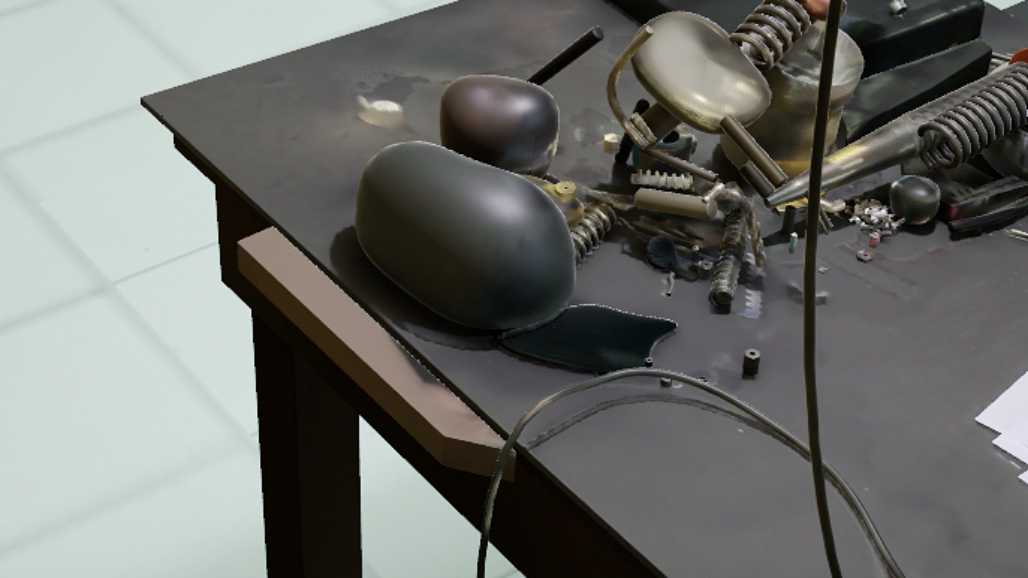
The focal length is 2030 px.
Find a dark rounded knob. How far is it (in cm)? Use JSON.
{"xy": [907, 196], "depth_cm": 112.1}
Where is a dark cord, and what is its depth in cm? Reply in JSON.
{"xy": [822, 122], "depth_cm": 65.1}
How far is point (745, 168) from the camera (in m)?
1.076
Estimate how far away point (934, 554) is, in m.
0.931
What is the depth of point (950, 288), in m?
1.092
